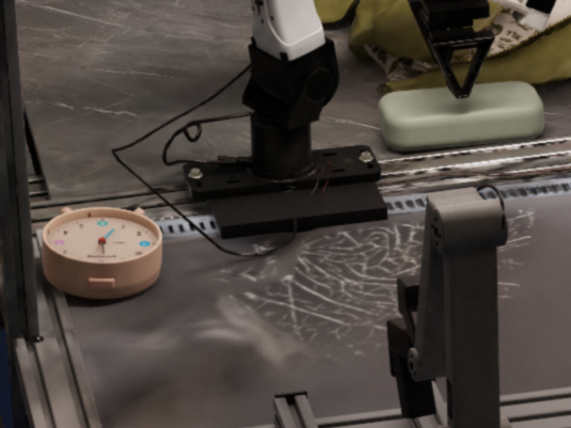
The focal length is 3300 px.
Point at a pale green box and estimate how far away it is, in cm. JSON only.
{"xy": [500, 104], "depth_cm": 351.7}
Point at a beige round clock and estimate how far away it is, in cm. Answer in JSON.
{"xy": [130, 252], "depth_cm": 325.0}
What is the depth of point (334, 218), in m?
3.364
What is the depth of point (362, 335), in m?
3.173
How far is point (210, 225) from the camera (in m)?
3.367
